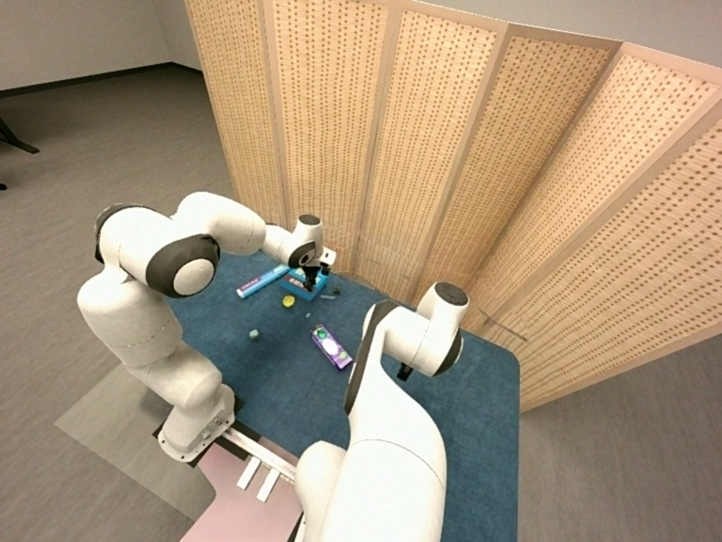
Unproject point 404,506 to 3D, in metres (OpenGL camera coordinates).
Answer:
(0.037, -0.197, -0.223)

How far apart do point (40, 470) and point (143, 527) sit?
58.5 cm

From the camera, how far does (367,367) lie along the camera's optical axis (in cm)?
37.7

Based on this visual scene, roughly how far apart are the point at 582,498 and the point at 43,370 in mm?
3119

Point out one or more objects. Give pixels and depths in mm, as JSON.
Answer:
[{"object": "cling film roll", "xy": [254, 283], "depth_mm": 1171}, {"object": "purple carton", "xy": [340, 354], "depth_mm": 1014}]

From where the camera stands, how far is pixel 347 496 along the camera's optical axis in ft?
0.769

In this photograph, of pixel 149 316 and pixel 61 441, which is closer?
pixel 149 316

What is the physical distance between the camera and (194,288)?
43.6 centimetres

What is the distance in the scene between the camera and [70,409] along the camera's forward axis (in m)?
1.431

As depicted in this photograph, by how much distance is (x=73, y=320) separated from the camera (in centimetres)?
174.7

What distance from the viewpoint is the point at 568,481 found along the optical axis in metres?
1.509

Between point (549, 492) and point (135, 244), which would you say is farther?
point (549, 492)

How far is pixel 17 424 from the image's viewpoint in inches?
53.57

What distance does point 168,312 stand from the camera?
0.507 metres

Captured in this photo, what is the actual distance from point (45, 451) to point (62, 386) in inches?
12.92

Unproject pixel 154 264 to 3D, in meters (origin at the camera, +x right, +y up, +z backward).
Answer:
(-0.306, 0.009, -0.395)

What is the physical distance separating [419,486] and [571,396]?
87.77 inches

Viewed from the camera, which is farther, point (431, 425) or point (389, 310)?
point (389, 310)
